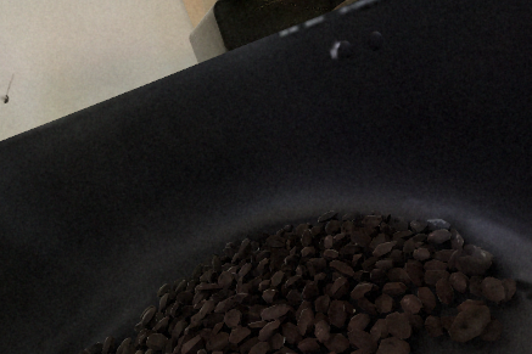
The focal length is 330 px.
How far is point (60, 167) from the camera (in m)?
0.18
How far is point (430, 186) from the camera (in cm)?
15.4
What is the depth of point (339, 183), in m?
0.19
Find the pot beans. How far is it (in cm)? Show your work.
Position in the image: (436, 276)
Edges: (375, 300), (494, 258)
Size in the image = sqrt((494 - 375)^2 + (300 - 258)^2) = 126 px
Physical size: about 4.4 cm
Depth = focal length * physical size / size in the image = 330 * 4.4 / 126 = 11.5 cm
